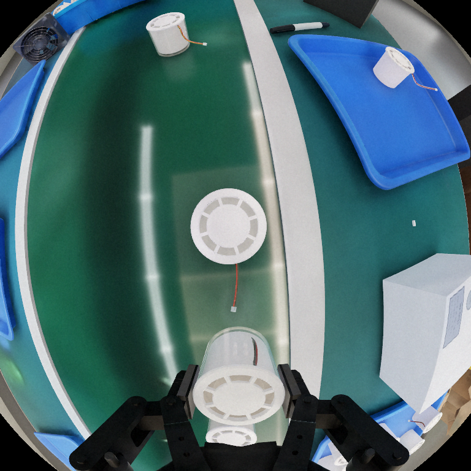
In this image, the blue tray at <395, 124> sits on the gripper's right.
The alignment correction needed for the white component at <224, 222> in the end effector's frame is 0.01 m left and 0.11 m up.
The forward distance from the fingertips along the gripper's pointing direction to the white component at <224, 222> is 0.03 m.
